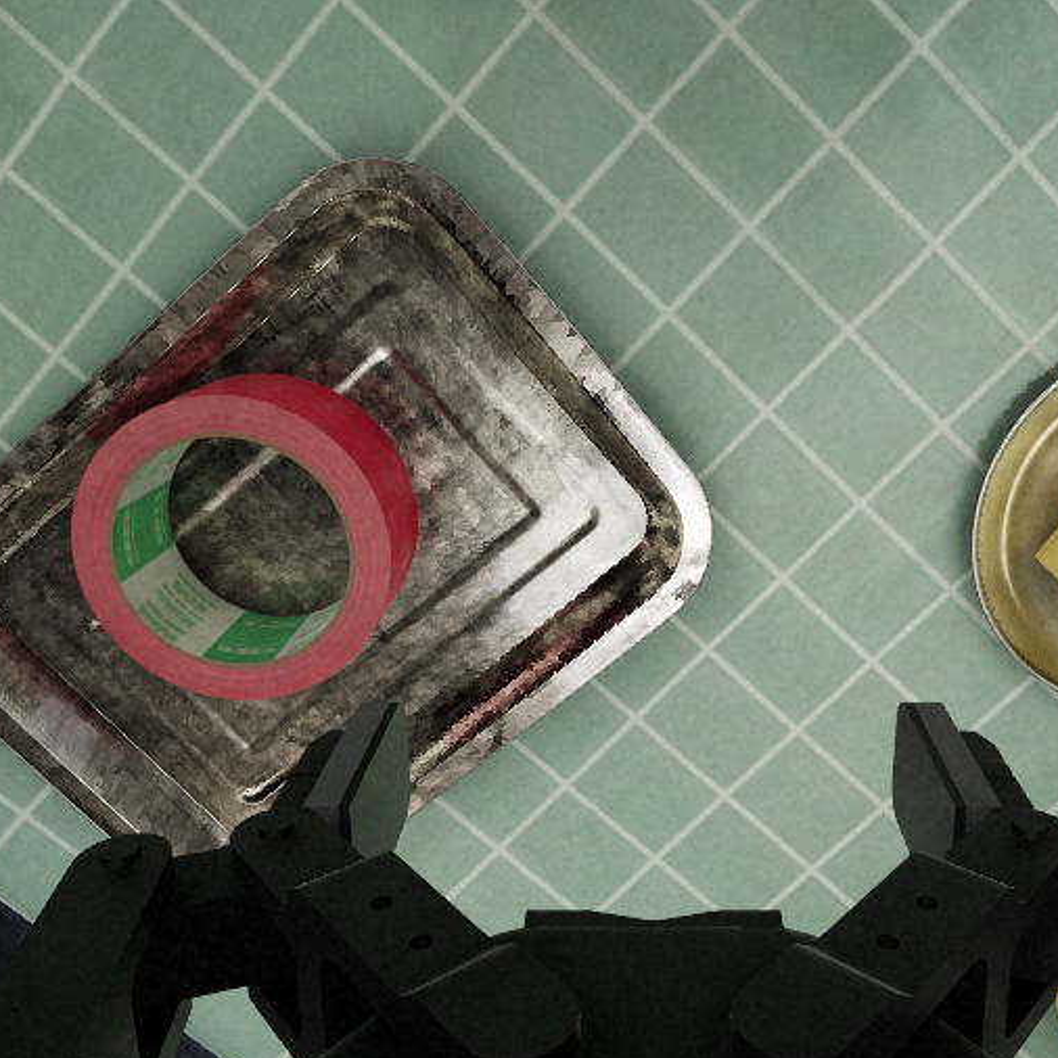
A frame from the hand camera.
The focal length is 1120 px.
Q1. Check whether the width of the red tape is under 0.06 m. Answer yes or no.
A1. No.

